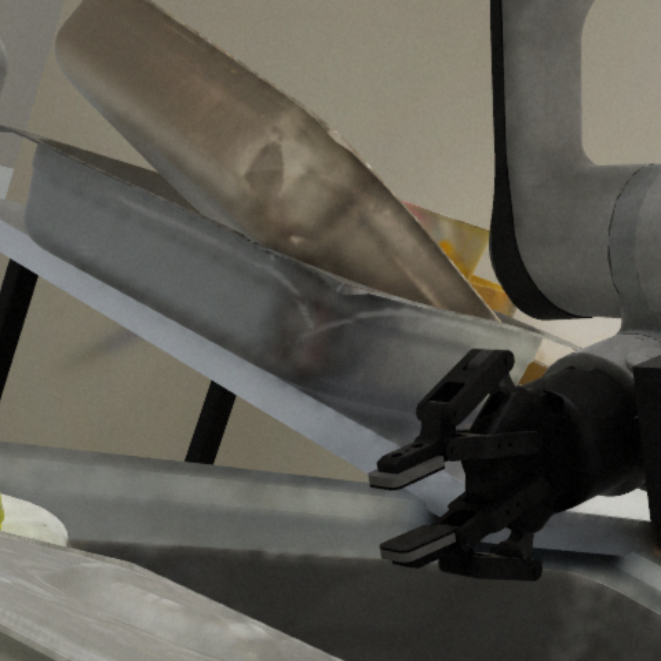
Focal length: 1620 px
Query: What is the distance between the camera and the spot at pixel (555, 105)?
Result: It's about 1.0 metres away.
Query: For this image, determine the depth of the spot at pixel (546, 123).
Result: Roughly 1.0 metres.
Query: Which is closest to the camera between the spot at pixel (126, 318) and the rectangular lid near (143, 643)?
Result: The rectangular lid near (143, 643), I think.
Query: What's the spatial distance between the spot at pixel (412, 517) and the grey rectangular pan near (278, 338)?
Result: Roughly 0.2 metres in a straight line.
